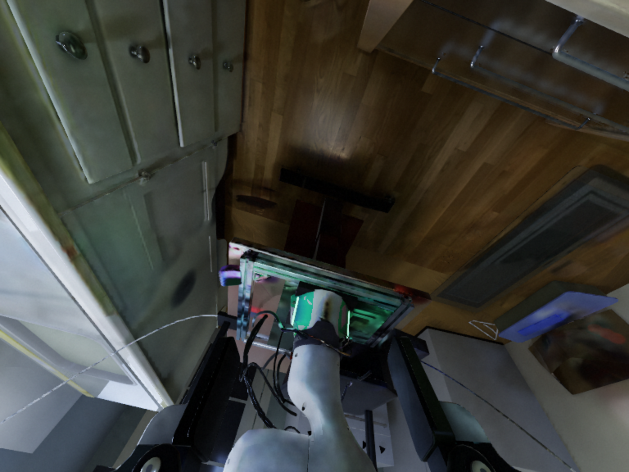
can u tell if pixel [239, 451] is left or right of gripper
left

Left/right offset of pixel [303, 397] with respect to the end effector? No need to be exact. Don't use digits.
left: two centimetres

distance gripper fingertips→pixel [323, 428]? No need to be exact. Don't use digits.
thirty-seven centimetres

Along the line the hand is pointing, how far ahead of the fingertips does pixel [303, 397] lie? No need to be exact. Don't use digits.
twelve centimetres

